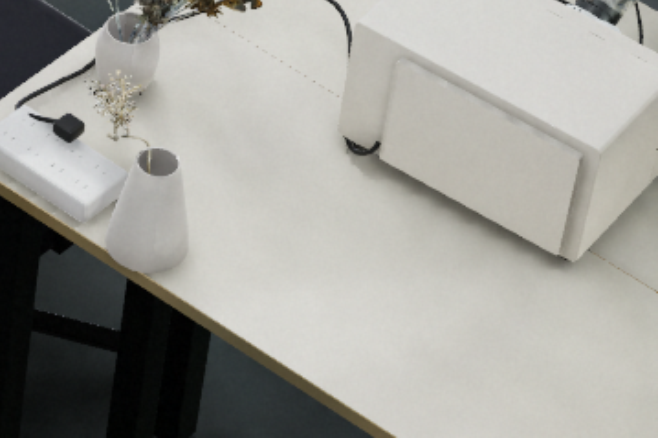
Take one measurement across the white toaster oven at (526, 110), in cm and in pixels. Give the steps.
Physical span ≈ 37.4 cm
Edge pixels: (359, 19), (652, 179)
Span in pixels = √((652 − 359)² + (179 − 19)²) = 334 px
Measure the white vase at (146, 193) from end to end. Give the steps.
Physical span ≈ 13.6 cm
Edge pixels: (146, 148), (146, 272)
Span in pixels = 272 − 148 = 124 px
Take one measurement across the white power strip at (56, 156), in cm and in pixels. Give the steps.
Physical span ≈ 9.4 cm
Edge pixels: (33, 190), (81, 121)
Span in pixels = √((81 − 33)² + (190 − 121)²) = 84 px
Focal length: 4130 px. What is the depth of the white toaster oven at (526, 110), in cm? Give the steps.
Distance = focal length × physical span / span in pixels = 4130 × 37.4 / 334 = 462.5 cm
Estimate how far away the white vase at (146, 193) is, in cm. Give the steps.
Distance = focal length × physical span / span in pixels = 4130 × 13.6 / 124 = 453.0 cm
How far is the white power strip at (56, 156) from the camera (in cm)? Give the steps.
Distance = focal length × physical span / span in pixels = 4130 × 9.4 / 84 = 462.2 cm
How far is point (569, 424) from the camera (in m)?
4.316
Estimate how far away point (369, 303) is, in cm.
442.2
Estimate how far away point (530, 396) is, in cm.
434.0
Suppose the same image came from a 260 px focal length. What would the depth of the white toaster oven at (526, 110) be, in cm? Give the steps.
Distance = focal length × physical span / span in pixels = 260 × 37.4 / 334 = 29.1 cm
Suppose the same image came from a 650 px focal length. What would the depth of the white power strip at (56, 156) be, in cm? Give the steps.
Distance = focal length × physical span / span in pixels = 650 × 9.4 / 84 = 72.7 cm
